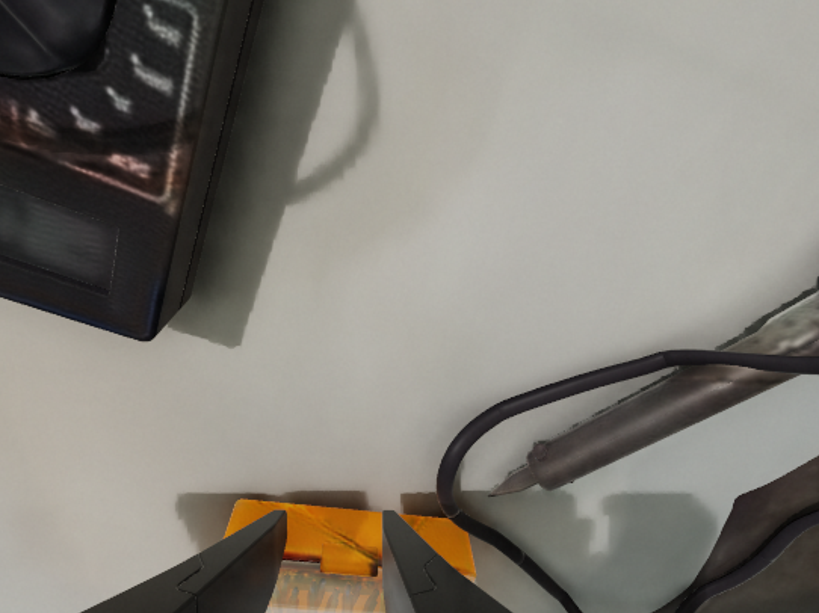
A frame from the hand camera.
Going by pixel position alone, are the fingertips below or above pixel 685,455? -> below
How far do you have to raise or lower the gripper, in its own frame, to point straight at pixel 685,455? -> 16 millimetres up
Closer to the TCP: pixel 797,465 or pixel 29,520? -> pixel 29,520
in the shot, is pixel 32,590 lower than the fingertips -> yes
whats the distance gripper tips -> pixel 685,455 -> 121 millimetres
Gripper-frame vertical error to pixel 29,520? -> 16 millimetres down
